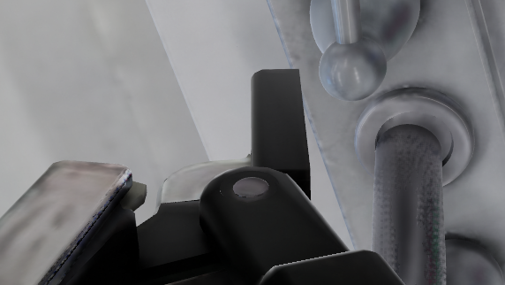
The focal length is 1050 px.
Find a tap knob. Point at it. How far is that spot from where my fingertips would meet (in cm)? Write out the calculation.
Where the fingertips would meet: pixel (448, 114), depth ≈ 16.9 cm
Tap knob: pixel (375, 20), depth ≈ 26.5 cm
Forward = object depth - fingertip depth = 26.5 - 16.9 = 9.6 cm
Right of the fingertips ≈ -0.2 cm
Down from the fingertips ≈ -1.7 cm
Total distance = sqrt(forward^2 + right^2 + down^2) = sqrt(9.6^2 + (-0.2)^2 + (-1.7)^2) = 9.8 cm
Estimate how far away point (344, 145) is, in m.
0.32
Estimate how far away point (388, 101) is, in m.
0.30
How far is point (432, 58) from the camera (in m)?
0.30
